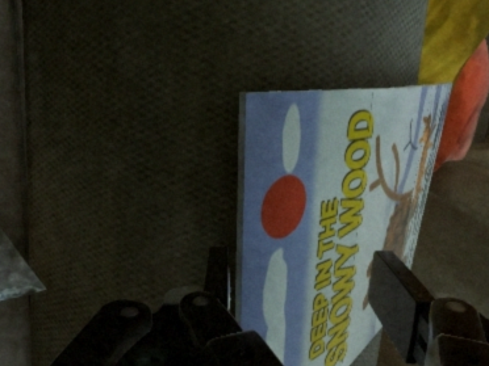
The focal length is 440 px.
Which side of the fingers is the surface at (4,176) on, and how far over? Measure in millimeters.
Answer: 146 to the left
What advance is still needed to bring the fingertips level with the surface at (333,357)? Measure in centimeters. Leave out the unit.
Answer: 4.1
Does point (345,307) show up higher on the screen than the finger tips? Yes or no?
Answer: No.
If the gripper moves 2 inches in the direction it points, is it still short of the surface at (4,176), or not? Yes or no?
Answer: Yes.
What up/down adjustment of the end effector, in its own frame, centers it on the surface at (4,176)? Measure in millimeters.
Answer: 16 up
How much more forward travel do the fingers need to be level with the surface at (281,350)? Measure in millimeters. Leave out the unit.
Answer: 13
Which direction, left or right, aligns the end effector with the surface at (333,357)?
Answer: right
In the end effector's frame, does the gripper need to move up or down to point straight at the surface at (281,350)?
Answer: down
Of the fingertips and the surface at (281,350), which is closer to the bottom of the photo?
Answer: The surface at (281,350).
